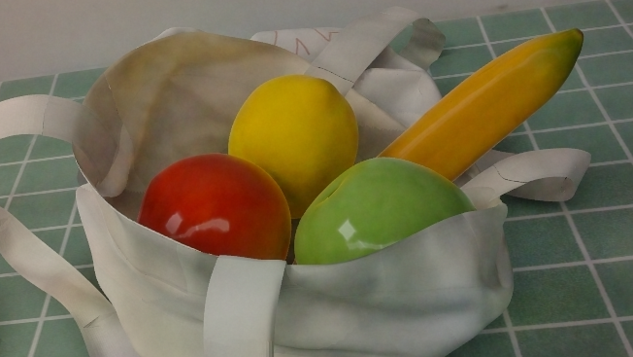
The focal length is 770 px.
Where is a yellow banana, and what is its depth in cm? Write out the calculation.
Pixel: (536, 76)
Opposite edges: (466, 78), (510, 132)
Apparent size = √((510 - 466)² + (132 - 78)²) = 70 px
Actual size ≈ 3.3 cm
Distance from the camera = focal length · actual size / apparent size = 770 · 3.3 / 70 = 36.3 cm
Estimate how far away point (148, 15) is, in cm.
59.0
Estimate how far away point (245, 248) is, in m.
0.32
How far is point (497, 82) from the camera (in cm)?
35.5
